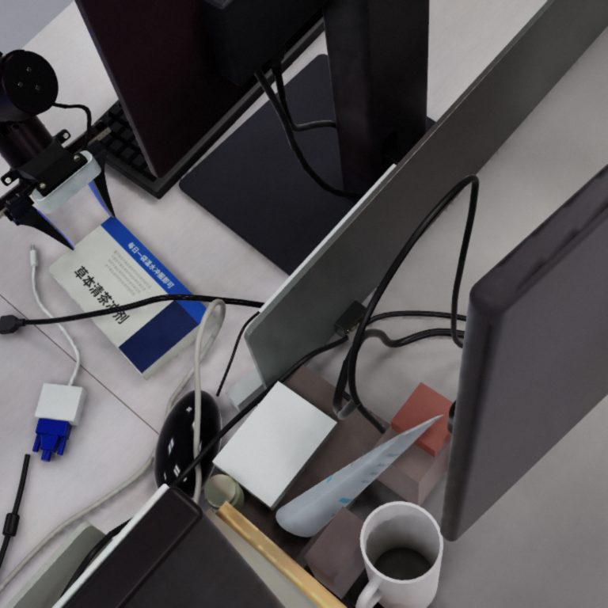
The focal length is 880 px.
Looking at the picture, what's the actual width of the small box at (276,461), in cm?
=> Approximately 9.9 centimeters.
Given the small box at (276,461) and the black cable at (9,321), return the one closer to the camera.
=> The small box.
